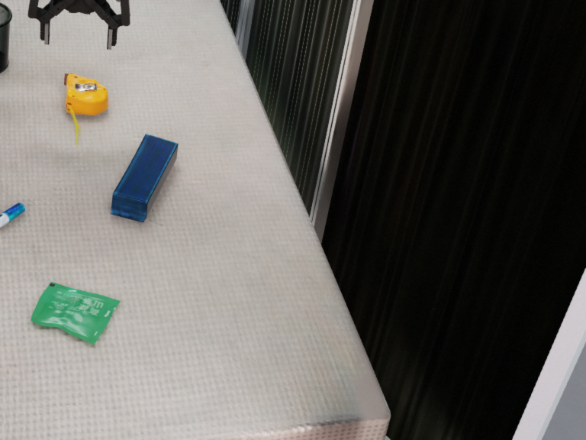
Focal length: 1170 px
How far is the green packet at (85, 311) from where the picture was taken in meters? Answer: Approximately 1.54m.
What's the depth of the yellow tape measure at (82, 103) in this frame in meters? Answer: Roughly 1.85m from the viewpoint.
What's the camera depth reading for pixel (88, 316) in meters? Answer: The depth is 1.53m.
